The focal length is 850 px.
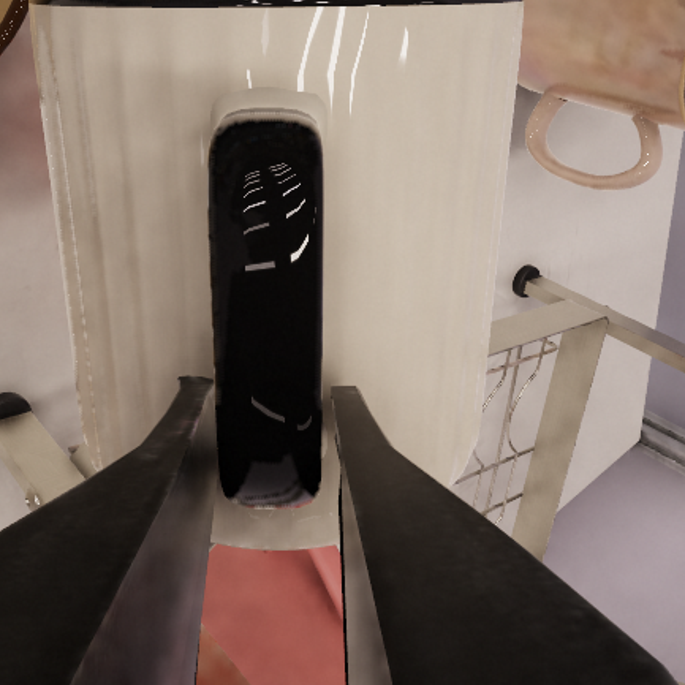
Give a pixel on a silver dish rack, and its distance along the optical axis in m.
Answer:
(587,340), 0.577 m

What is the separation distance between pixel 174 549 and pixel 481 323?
0.260ft

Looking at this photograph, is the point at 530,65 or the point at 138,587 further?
the point at 530,65

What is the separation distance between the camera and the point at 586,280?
2.253 ft

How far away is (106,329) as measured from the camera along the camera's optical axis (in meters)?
0.147

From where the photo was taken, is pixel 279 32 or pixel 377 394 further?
pixel 377 394

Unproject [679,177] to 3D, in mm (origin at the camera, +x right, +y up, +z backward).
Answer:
(314, 154, -800)

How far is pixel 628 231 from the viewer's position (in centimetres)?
70.1

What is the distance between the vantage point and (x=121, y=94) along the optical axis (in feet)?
0.408

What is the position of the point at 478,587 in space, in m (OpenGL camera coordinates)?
(0.012, -0.022, -0.079)

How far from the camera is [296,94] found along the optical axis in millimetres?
119

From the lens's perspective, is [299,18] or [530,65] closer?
[299,18]

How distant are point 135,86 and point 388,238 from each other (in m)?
0.045

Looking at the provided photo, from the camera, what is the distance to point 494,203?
151 millimetres

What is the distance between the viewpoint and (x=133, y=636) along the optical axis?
8.2 cm

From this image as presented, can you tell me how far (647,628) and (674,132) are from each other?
0.438 meters

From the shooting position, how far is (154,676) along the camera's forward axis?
89 mm
